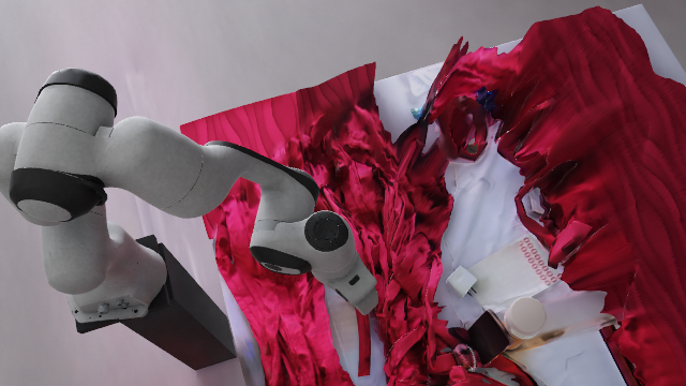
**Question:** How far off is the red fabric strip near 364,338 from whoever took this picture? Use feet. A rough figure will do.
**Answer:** Roughly 5 ft

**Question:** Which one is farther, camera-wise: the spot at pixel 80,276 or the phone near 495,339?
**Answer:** The phone near 495,339

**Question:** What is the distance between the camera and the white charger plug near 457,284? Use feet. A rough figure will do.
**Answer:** Roughly 5 ft

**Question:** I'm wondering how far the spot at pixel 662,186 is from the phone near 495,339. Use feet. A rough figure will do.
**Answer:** Roughly 2 ft

